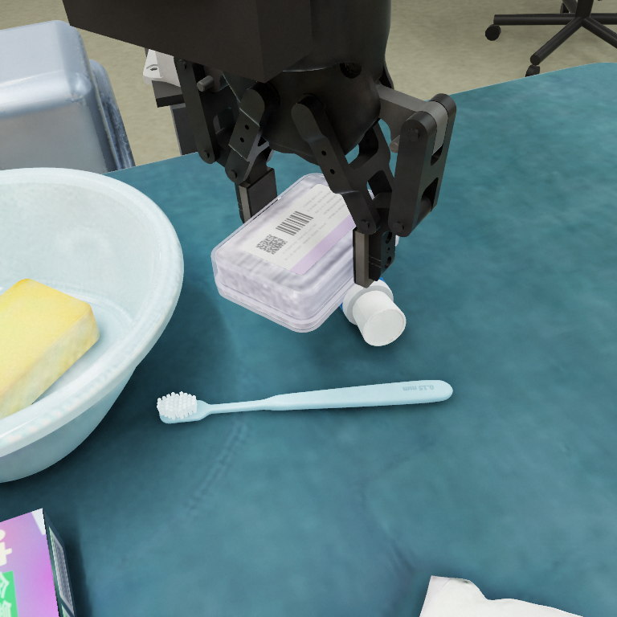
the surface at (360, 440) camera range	41 centimetres
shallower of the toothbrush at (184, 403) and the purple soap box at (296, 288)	The purple soap box
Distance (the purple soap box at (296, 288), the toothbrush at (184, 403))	15 centimetres
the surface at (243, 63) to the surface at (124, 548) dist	28 centimetres
